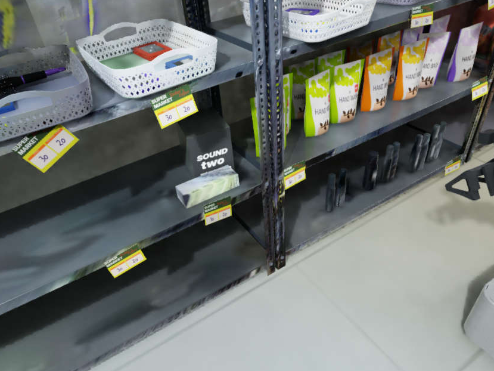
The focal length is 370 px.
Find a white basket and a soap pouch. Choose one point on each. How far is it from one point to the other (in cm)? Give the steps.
White basket: at (289, 32), depth ~ 102.5 cm
Soap pouch: at (344, 86), depth ~ 129.1 cm
Offset across the image ~ 24.4 cm
Depth offset = 129.1 - 102.5 = 26.6 cm
Straight-line distance = sqrt(offset across the image**2 + depth offset**2) = sqrt(24.4**2 + 26.6**2) = 36.1 cm
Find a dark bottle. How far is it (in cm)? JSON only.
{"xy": [331, 194], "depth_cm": 150.0}
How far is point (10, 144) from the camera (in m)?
0.716
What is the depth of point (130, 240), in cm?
100.7
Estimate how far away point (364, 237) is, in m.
1.541
